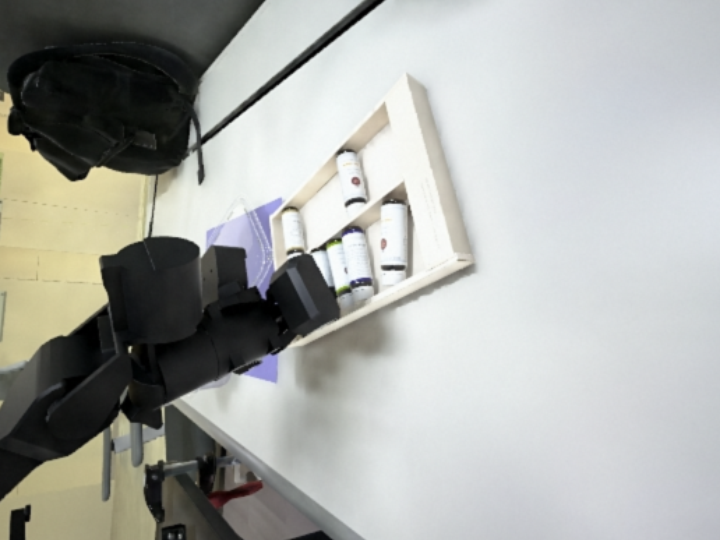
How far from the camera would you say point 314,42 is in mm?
598

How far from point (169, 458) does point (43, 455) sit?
1.89 meters

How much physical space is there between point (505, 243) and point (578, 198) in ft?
0.19

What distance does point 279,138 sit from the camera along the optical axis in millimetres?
660

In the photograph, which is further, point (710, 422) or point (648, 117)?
point (648, 117)

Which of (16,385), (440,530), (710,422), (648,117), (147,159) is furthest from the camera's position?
(147,159)

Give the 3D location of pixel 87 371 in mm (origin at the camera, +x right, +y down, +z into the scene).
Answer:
(-192, 71, 302)

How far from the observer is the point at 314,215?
22.06 inches

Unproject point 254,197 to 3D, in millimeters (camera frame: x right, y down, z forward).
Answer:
(-172, -118, 717)

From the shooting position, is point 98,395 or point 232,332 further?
point 232,332

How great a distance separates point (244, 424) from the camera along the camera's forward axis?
0.68m

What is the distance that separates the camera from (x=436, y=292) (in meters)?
0.39

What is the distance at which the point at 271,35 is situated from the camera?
71.0 cm

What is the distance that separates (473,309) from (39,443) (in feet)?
1.08

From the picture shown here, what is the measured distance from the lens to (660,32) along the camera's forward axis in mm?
271

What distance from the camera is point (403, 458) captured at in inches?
16.03

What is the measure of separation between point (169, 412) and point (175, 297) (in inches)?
77.73
